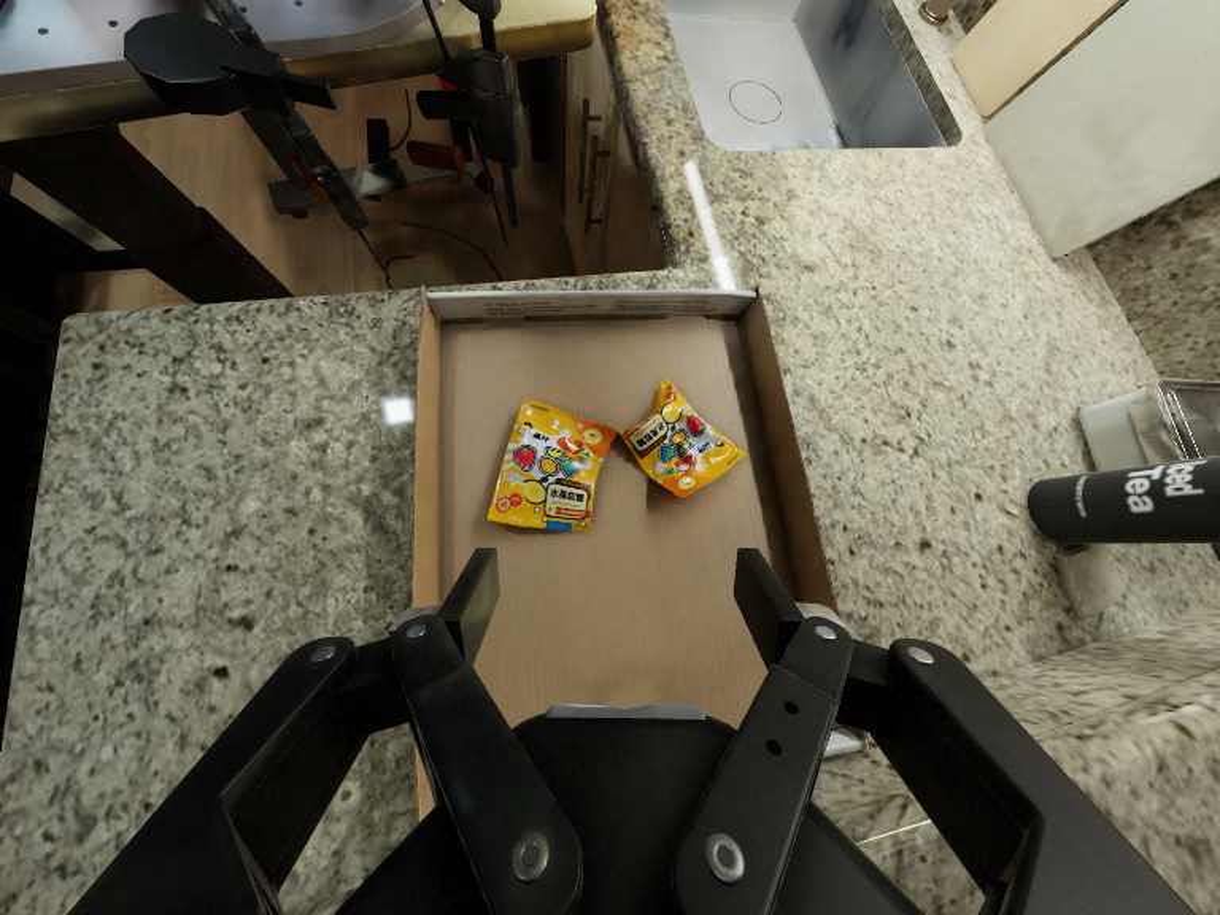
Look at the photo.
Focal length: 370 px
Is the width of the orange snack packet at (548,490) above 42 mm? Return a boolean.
true

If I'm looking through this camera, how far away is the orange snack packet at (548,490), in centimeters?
31.5 cm

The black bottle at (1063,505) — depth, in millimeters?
369 mm

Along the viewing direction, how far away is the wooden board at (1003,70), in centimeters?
52.9 cm

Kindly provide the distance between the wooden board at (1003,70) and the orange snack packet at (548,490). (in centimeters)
87.6 cm

